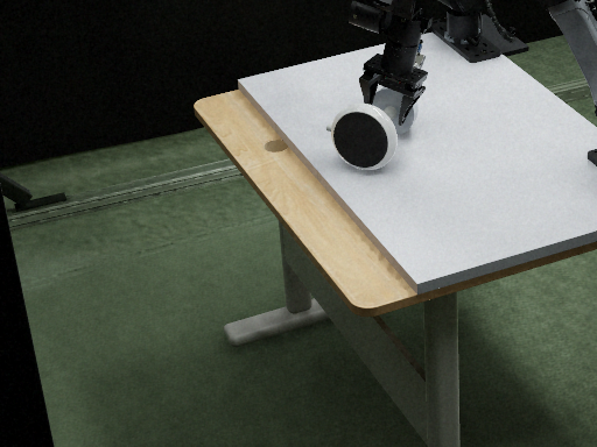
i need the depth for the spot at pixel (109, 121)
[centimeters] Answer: 392
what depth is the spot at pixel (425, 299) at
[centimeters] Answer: 235
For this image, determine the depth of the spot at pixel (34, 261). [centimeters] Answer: 352
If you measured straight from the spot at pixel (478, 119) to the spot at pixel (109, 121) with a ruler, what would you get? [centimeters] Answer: 142
